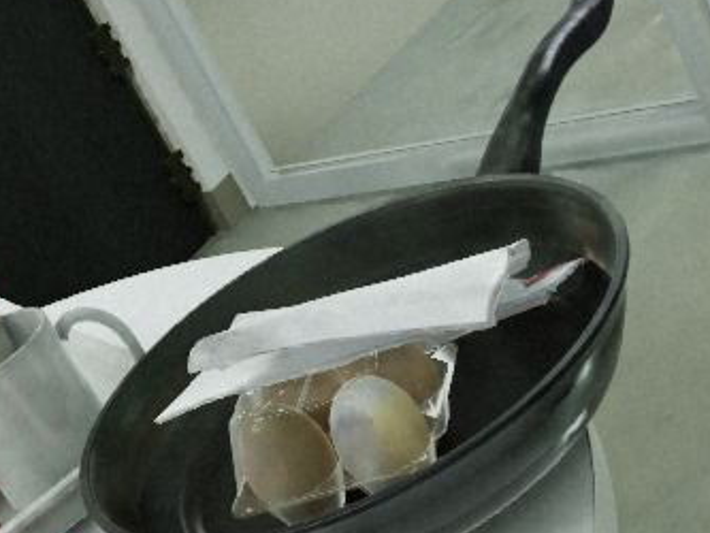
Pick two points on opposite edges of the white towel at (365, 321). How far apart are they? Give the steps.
True size ≈ 3.2 cm
Edges: (356, 288), (374, 353)
Size in the image = sqrt((374 - 356)^2 + (353 - 288)^2) = 67 px
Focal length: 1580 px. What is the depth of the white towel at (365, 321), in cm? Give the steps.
Distance from the camera = focal length * true size / size in the image = 1580 * 3.2 / 67 = 75.5 cm
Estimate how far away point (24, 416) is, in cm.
91.9
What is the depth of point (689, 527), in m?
1.804
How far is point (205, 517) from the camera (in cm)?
84.6
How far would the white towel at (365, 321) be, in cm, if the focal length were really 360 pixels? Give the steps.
Distance from the camera = focal length * true size / size in the image = 360 * 3.2 / 67 = 17.2 cm
